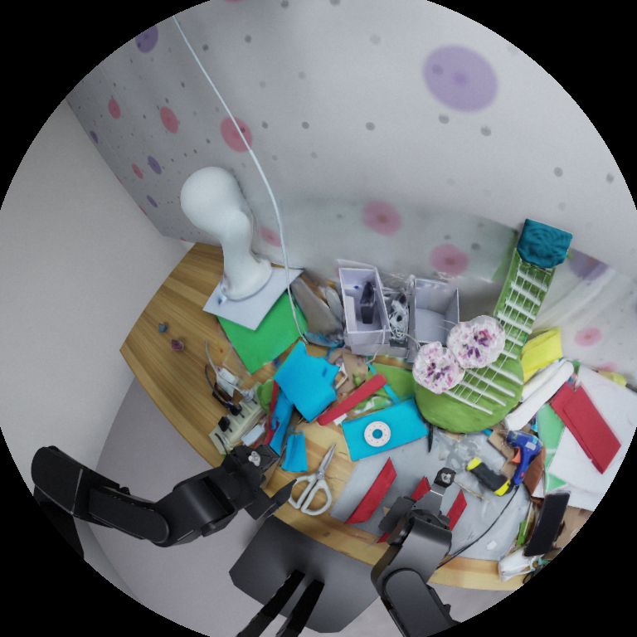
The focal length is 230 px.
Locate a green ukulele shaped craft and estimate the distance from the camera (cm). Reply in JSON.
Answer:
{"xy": [492, 388], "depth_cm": 31.6}

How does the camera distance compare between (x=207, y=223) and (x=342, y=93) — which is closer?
(x=342, y=93)

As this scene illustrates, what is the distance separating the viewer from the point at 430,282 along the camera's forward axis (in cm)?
43.8

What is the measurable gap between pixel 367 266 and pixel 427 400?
314 mm

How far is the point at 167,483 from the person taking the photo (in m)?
1.05

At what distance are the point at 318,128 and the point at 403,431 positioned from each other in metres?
0.57

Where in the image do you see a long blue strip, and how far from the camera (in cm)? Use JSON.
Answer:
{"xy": [281, 410], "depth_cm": 46.8}

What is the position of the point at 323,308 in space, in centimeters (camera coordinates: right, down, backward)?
(1.1, -2.6, -58.1)

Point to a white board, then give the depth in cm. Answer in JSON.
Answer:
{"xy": [262, 303], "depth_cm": 63.8}

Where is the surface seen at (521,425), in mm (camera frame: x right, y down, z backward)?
(419, 222, -311)

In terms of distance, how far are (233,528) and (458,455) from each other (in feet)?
4.27

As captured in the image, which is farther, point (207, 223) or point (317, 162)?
point (207, 223)

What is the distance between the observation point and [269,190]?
34.9cm

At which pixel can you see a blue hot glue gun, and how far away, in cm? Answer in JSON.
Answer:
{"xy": [529, 444], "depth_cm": 28.9}

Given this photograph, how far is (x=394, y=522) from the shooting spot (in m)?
0.25

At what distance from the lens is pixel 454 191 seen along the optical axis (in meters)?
0.26

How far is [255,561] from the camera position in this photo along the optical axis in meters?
0.58

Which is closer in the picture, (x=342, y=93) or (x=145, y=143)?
(x=342, y=93)

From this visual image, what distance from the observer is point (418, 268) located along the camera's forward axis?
42.6 centimetres

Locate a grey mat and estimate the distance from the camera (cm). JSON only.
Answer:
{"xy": [410, 465], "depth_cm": 37.8}

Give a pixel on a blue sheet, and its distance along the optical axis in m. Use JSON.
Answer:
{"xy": [404, 415], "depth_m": 0.425}

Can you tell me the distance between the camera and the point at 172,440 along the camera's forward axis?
1216 millimetres

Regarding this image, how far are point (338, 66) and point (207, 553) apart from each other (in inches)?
78.97
